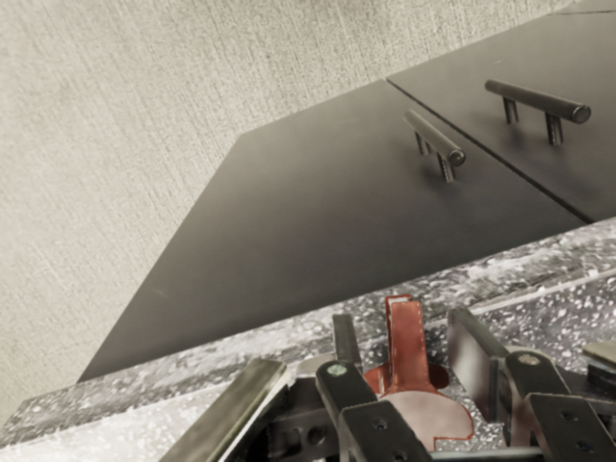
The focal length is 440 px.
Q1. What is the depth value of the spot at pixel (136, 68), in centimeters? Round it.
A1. 96 cm

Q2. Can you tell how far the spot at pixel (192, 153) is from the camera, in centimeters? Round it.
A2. 104 cm

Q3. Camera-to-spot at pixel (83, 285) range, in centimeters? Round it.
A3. 119 cm

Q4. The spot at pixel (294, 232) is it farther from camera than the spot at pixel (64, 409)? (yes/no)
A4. yes

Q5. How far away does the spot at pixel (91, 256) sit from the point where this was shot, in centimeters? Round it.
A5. 115 cm

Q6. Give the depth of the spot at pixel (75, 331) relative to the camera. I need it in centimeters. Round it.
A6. 126 cm

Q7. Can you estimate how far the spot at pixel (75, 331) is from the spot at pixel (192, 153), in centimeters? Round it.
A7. 65 cm

